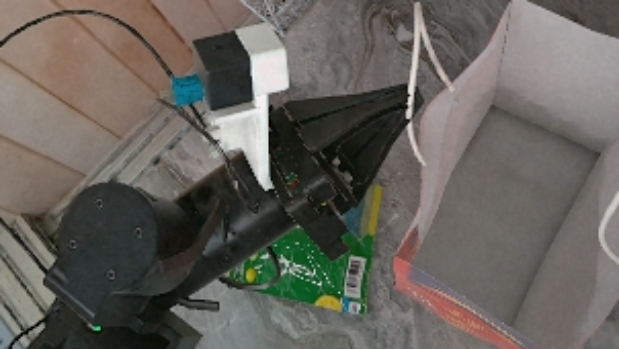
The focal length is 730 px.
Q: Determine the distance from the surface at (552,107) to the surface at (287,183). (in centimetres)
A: 35.6 cm
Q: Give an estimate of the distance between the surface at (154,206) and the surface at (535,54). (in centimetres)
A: 35.3 cm
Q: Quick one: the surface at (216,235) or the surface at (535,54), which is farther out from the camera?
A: the surface at (535,54)
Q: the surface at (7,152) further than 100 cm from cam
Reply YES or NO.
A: NO
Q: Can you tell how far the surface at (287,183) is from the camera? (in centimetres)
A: 42.3 cm
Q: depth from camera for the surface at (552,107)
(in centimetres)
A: 68.8 cm
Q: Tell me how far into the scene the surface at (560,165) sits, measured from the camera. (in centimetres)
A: 74.3 cm
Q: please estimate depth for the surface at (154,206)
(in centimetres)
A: 37.8 cm
